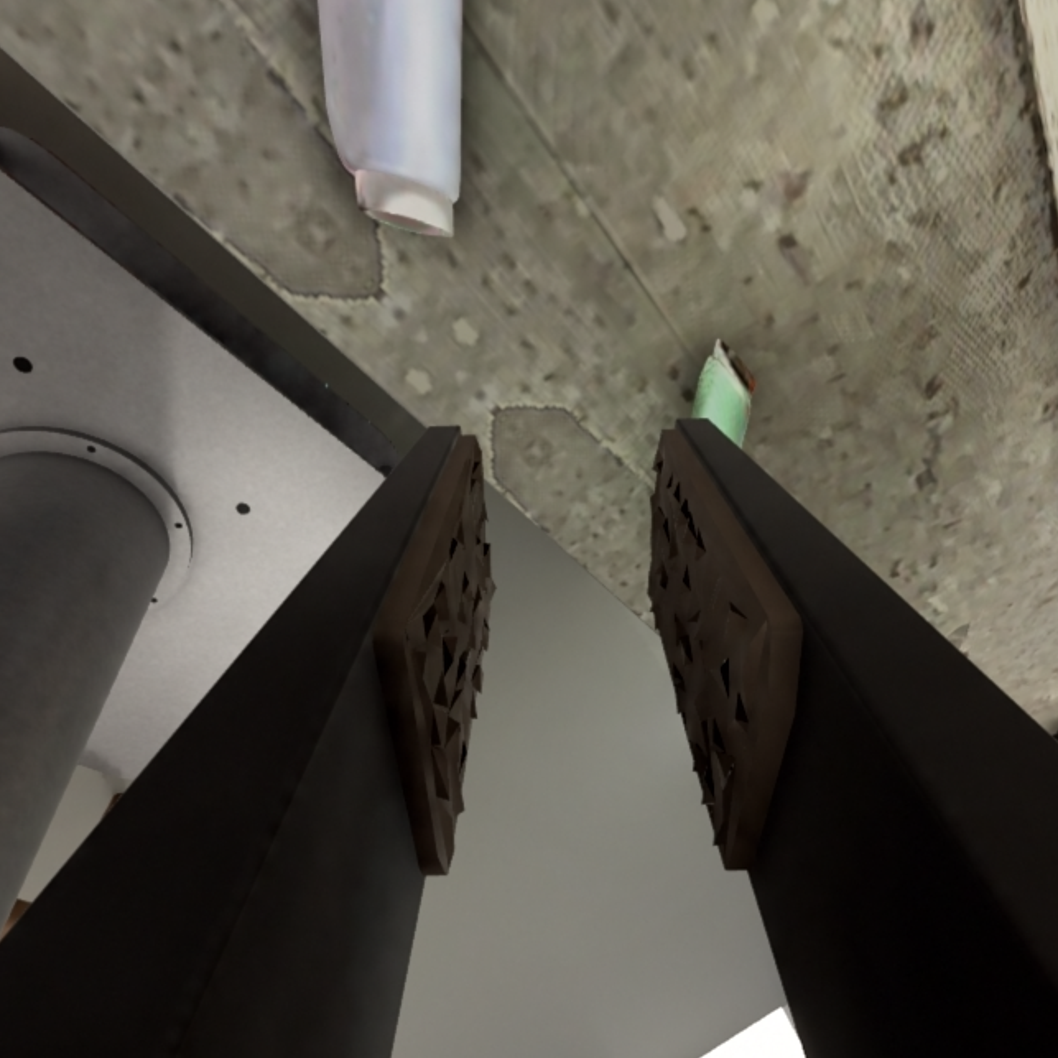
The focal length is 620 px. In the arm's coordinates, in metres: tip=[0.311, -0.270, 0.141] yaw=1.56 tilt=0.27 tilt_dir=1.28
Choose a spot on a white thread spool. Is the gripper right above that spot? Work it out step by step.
White thread spool: pixel (417, 25)
Going straight down, the gripper lands at: (477, 377)
Offset right in the picture ≈ -0.006 m
Offset up in the picture ≈ 0.058 m
Picture right, in the arm's axes = (cos(yaw), sin(yaw)) = (cos(1.56), sin(1.56)) = (0.011, 1.000)
Picture up, in the arm's axes = (-sin(yaw), cos(yaw)) = (-1.000, 0.011)
Move = offset right × picture right + offset up × picture up = -0.006 × (0.011, 1.000) + 0.058 × (-1.000, 0.011) = (-0.058, -0.005) m
Goal = tip + move = (0.311, -0.270) + (-0.058, -0.005) = (0.253, -0.275) m
Distance to move = √((-0.058)² + (-0.005)²) = 0.058 m
Lined up (within 0.02 m)? 0.058 ≥ 0.02, so no
